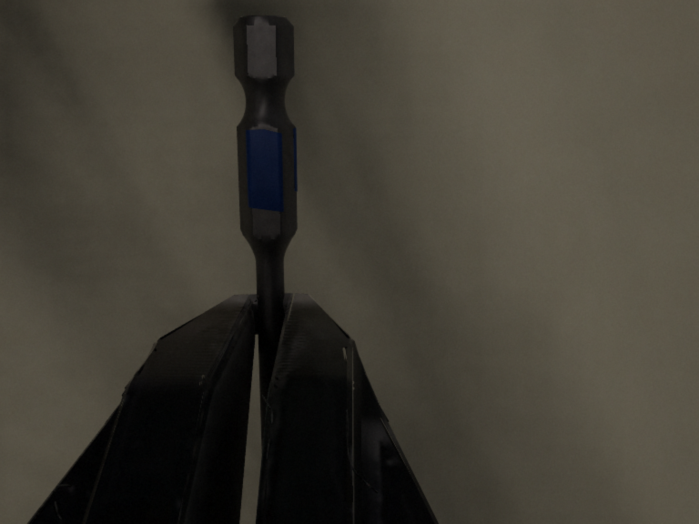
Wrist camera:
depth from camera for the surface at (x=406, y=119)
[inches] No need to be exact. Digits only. 8
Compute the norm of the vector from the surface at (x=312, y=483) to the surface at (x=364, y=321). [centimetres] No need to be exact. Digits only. 13
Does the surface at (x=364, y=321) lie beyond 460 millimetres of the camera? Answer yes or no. No
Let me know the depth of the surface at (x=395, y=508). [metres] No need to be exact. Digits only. 0.07
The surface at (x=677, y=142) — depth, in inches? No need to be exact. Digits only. 8
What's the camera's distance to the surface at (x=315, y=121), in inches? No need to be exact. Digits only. 7
